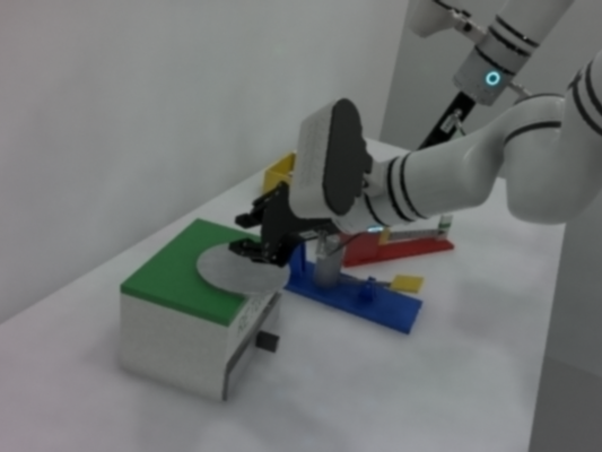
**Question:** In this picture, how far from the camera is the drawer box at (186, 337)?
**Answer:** In this image, the depth of the drawer box at (186, 337) is roughly 61.3 centimeters.

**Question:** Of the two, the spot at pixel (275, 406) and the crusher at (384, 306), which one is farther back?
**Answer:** Between the spot at pixel (275, 406) and the crusher at (384, 306), the more distant from the lens is the crusher at (384, 306).

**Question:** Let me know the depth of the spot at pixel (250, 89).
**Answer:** From where the picture was taken, the spot at pixel (250, 89) is about 107.8 centimeters away.

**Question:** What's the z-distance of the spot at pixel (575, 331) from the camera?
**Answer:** The depth of the spot at pixel (575, 331) is 194.8 centimeters.

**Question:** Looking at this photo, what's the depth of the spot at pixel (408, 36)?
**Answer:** From where the picture was taken, the spot at pixel (408, 36) is about 183.4 centimeters away.

